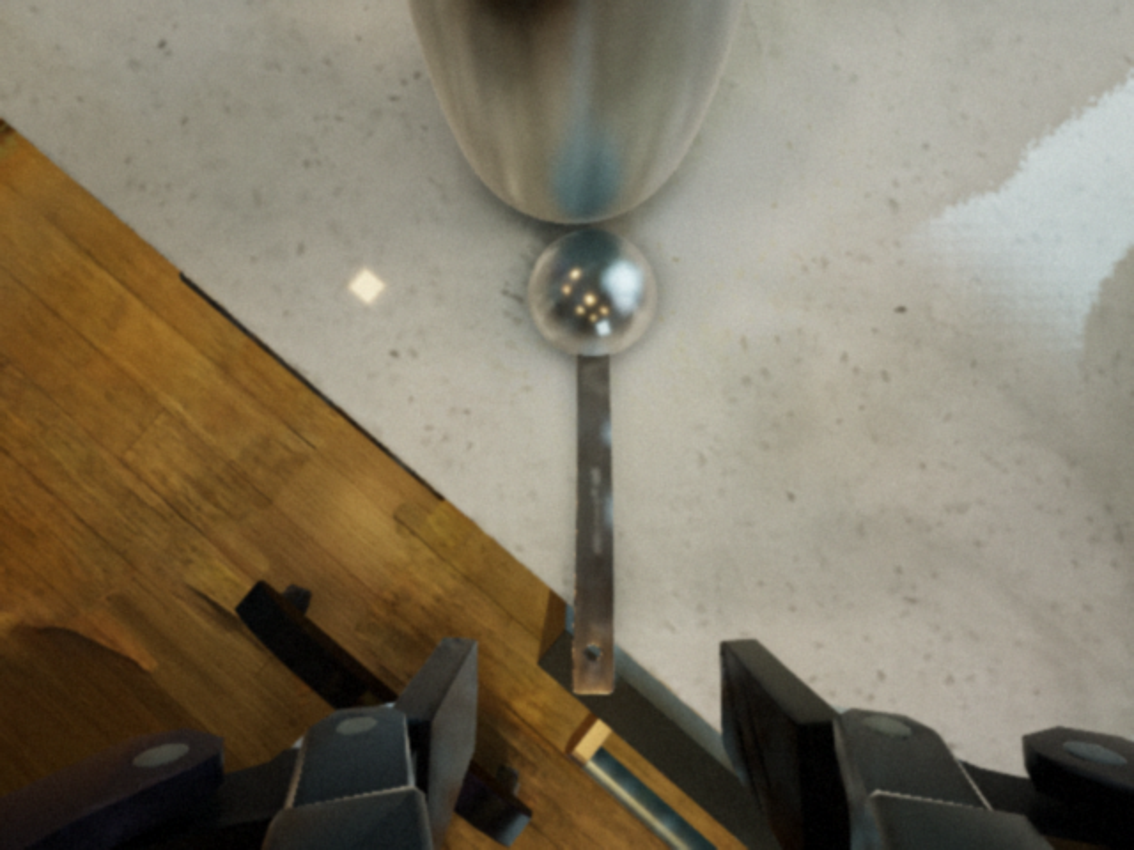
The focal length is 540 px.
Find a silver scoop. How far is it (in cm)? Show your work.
Position in the image: (599, 312)
Opposite edges: (592, 228), (592, 693)
Size in pixels = 693 - 228 = 465 px
Physical size ≈ 14.5 cm
Depth = focal length × physical size / size in pixels = 540 × 14.5 / 465 = 16.8 cm
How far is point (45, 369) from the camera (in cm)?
111.9
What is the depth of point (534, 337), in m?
0.183
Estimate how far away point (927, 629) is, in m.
0.174
